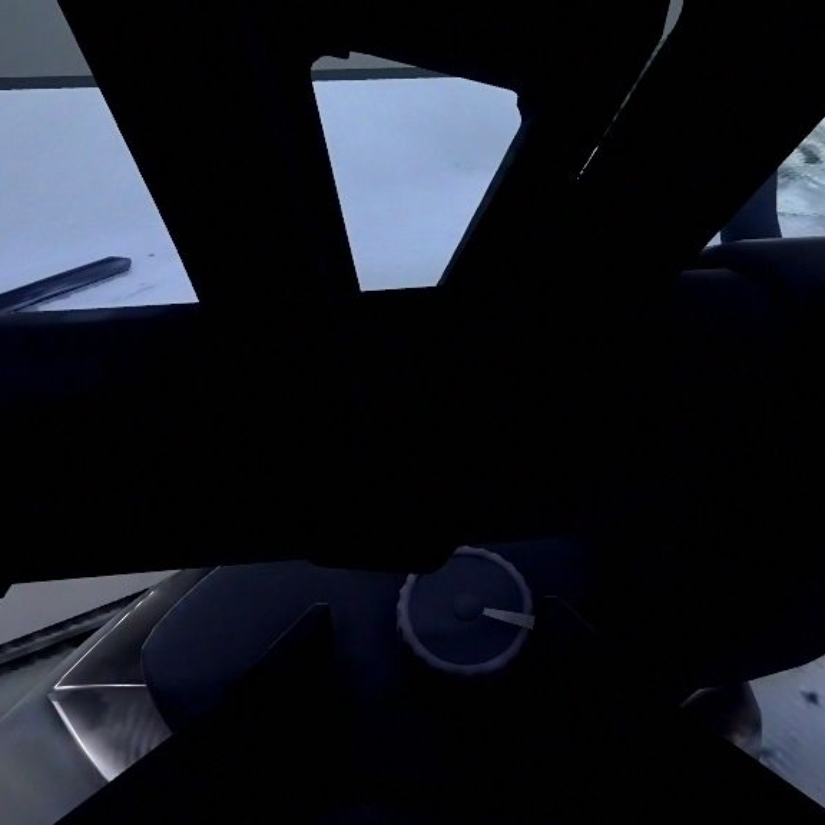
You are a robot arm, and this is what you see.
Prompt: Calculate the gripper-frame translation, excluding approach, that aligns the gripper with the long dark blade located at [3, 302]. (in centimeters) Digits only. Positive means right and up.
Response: -22.1, +1.7

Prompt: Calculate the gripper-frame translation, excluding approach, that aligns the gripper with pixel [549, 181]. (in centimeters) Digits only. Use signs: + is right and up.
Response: +1.9, +7.9

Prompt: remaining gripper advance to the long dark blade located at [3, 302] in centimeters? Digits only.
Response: 21.4

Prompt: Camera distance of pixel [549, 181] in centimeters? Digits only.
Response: 8.6

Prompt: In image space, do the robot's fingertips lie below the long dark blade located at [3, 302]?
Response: yes

